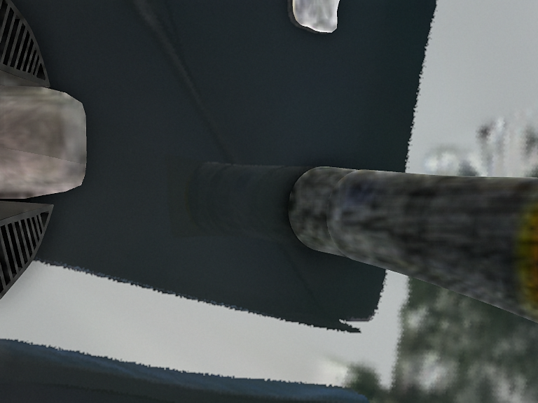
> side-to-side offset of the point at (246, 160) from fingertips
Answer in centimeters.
Probably 6.2 cm right.
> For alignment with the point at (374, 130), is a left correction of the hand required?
nope
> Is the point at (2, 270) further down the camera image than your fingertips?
Yep.
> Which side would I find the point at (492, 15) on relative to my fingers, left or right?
right
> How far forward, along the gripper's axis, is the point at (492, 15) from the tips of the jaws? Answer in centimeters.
Around 14.7 cm forward.
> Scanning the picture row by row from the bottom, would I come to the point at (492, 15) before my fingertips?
Nope.
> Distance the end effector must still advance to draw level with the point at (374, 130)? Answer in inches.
The point at (374, 130) is 3.9 in ahead.
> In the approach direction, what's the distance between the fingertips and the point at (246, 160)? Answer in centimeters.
Around 5.8 cm forward.
